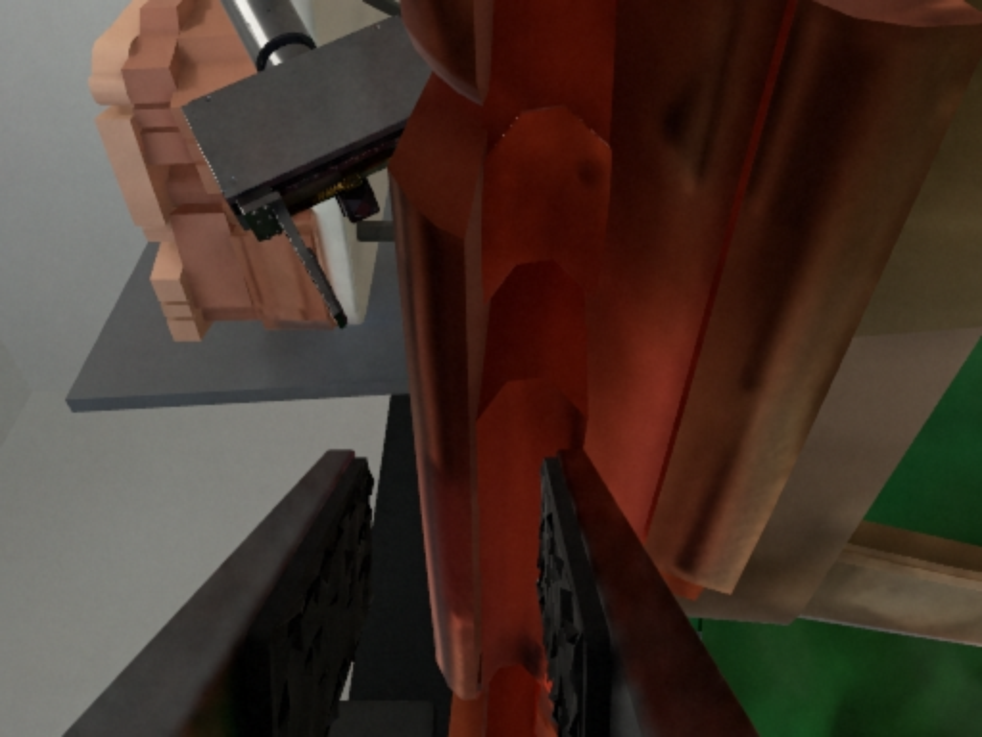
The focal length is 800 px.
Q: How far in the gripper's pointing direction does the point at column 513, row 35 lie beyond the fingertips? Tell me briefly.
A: It's 2.3 centimetres.
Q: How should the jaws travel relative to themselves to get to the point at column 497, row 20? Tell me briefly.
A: Looks like 0.6 centimetres to the right, 7.5 centimetres up and 2.3 centimetres forward.
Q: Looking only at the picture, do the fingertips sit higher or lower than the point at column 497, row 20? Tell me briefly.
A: In the picture, the fingertips appear lower than the point at column 497, row 20.
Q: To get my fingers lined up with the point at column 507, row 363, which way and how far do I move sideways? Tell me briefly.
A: Close to 0.8 centimetres to the right.
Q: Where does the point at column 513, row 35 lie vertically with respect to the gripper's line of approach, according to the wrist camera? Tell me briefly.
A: Move 7.3 centimetres up.
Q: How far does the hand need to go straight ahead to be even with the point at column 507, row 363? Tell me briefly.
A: Approximately 2.9 centimetres.
